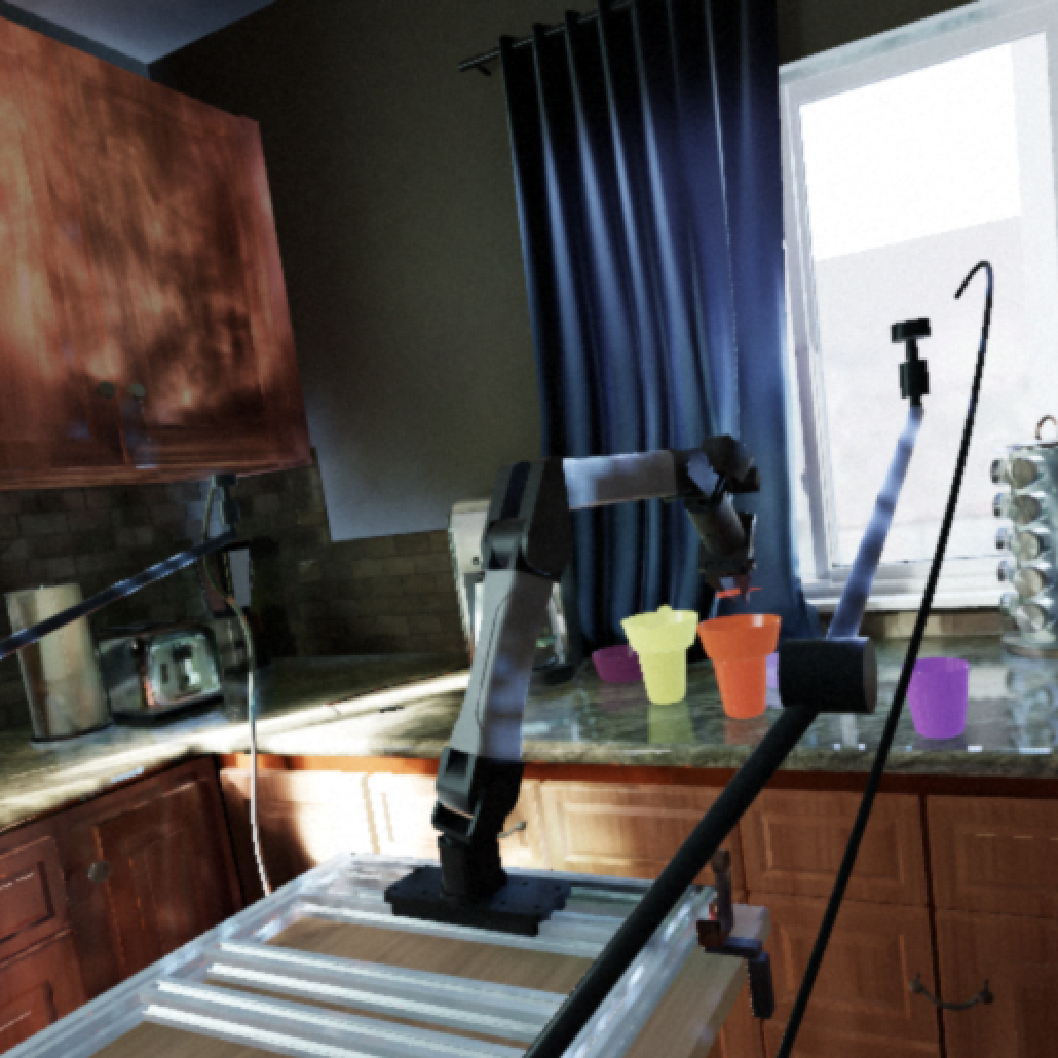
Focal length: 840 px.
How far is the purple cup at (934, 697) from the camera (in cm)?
95.4
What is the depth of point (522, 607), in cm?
89.0
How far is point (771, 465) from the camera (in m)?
1.526
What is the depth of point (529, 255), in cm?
169.4
